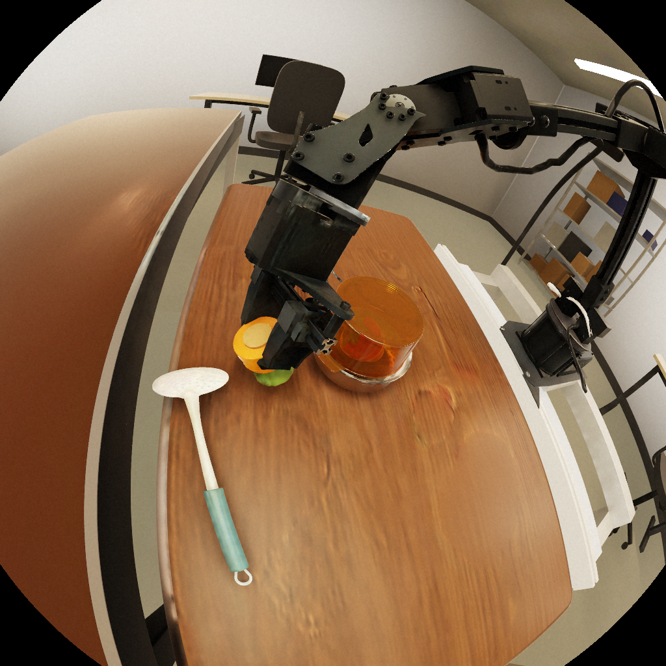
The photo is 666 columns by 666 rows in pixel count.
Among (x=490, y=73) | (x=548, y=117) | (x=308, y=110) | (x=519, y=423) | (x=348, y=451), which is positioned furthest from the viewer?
(x=308, y=110)

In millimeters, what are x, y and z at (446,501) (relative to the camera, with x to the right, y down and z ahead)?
(98, 145, 196)

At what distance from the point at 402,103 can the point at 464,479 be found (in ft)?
0.94

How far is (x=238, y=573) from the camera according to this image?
126 millimetres

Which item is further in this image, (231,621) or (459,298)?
(459,298)

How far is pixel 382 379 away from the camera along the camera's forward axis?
26.2 centimetres

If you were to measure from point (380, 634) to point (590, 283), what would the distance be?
0.44 metres

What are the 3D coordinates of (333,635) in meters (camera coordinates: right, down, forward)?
(0.000, 0.203, 0.108)

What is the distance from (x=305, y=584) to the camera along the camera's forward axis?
0.433ft

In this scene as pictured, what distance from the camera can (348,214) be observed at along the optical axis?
0.14m

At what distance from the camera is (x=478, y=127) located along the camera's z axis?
0.10 m

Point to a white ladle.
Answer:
(218, 508)

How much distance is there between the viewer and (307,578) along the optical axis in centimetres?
13.5

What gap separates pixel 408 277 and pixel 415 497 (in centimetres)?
30.3

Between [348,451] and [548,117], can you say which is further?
[348,451]

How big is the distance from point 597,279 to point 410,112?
13.19 inches

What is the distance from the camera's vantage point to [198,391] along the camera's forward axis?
165 mm

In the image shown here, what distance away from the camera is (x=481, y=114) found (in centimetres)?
9.5
